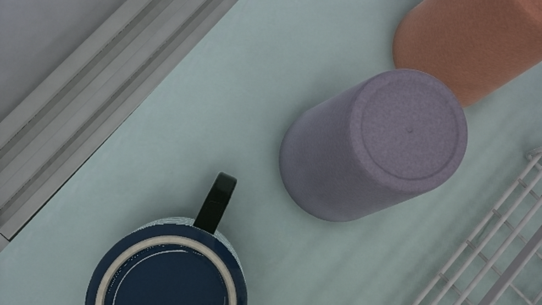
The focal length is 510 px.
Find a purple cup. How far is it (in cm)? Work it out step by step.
Pixel: (371, 126)
Edges: (345, 90), (400, 202)
Size in the image = sqrt((400 - 345)^2 + (202 - 90)^2) = 125 px
Actual size: about 6.3 cm
Distance = focal length * actual size / size in the image = 510 * 6.3 / 125 = 25.7 cm
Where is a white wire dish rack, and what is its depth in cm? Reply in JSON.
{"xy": [529, 252], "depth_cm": 25.4}
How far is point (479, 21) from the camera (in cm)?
28.7
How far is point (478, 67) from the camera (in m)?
0.314
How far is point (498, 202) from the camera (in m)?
0.362
